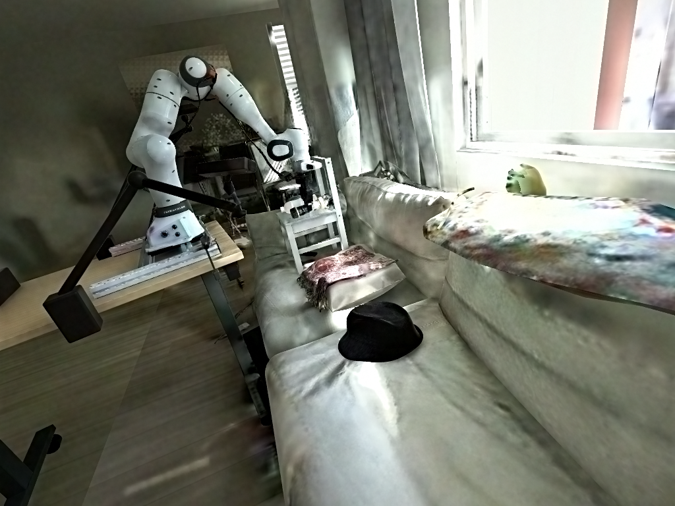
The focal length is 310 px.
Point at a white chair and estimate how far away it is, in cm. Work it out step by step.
Location: (308, 224)
Edge pixels: (278, 220), (340, 208)
Apparent size = sqrt((340 - 278)^2 + (220 - 208)^2) = 63 px
Actual size: about 31.4 cm
Depth = focal length * actual size / apparent size = 310 * 31.4 / 63 = 154.5 cm
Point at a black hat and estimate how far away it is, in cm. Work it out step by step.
Location: (381, 337)
Edge pixels: (346, 331), (421, 331)
Apparent size = 421 - 346 = 75 px
Actual size: about 24.6 cm
Depth = focal length * actual size / apparent size = 310 * 24.6 / 75 = 101.7 cm
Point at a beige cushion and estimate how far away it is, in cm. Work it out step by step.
Location: (364, 291)
Edge pixels: (327, 300), (404, 274)
Apparent size = sqrt((404 - 327)^2 + (300 - 274)^2) = 81 px
Actual size: about 32.0 cm
Depth = focal length * actual size / apparent size = 310 * 32.0 / 81 = 122.5 cm
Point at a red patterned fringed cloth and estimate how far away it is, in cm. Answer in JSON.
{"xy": [346, 270], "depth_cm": 120.0}
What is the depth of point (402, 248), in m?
1.34
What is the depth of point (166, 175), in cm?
112.7
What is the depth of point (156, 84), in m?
1.10
